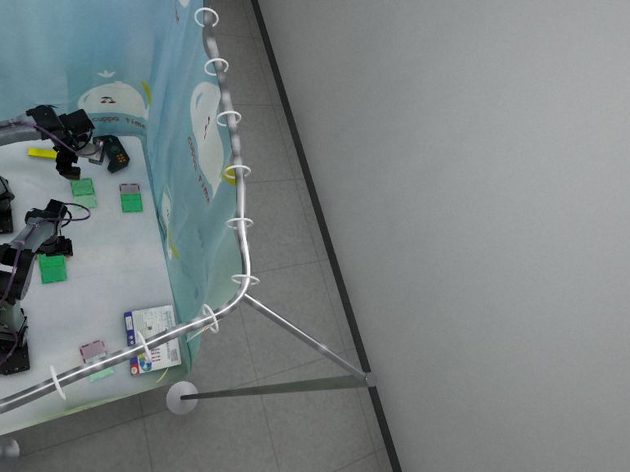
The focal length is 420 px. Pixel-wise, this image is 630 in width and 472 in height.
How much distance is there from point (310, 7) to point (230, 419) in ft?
8.140

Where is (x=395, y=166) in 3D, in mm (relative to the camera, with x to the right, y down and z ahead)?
(416, -357, 2164)

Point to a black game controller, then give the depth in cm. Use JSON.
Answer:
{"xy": [120, 157], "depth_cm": 164.7}

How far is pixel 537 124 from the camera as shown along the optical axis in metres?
1.503

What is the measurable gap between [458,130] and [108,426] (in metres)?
2.087

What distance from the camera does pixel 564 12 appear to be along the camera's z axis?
1.378 m

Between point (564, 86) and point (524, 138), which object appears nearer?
point (564, 86)

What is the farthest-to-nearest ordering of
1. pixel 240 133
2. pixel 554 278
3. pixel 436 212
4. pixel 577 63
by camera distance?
pixel 240 133, pixel 436 212, pixel 554 278, pixel 577 63

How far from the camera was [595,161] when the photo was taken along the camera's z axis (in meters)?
1.358

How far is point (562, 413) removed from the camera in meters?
1.564

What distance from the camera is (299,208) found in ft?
9.402

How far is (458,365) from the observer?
6.478ft

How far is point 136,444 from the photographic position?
6.551 ft

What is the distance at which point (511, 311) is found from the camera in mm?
1693

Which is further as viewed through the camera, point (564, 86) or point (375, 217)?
point (375, 217)

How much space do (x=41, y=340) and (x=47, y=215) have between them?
0.437 meters

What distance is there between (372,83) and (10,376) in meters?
2.000

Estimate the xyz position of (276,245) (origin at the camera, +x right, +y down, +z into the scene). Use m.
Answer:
(-0.249, 0.060, 2.689)
